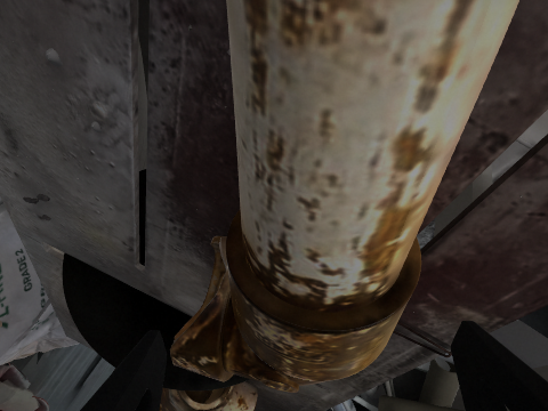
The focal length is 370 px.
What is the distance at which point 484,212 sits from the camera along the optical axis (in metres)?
0.191

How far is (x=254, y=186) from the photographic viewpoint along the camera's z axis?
12.2cm

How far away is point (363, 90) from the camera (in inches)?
3.23

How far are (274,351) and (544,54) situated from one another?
0.162m

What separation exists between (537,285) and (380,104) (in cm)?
19.3

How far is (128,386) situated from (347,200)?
0.240 ft

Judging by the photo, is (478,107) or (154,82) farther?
(154,82)

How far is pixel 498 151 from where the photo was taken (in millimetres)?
166

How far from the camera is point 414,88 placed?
82 millimetres

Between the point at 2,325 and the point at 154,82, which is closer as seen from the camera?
the point at 154,82

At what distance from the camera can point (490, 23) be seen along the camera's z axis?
3.05 inches

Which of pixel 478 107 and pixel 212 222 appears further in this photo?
pixel 212 222

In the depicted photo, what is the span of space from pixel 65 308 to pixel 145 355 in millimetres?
602

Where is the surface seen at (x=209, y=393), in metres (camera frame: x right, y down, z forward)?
(-0.092, 0.270, 0.530)

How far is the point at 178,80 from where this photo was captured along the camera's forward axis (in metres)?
0.204

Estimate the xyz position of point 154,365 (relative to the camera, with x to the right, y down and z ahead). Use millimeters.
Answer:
(-34, 45, 104)

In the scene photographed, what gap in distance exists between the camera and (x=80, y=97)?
24.2 cm
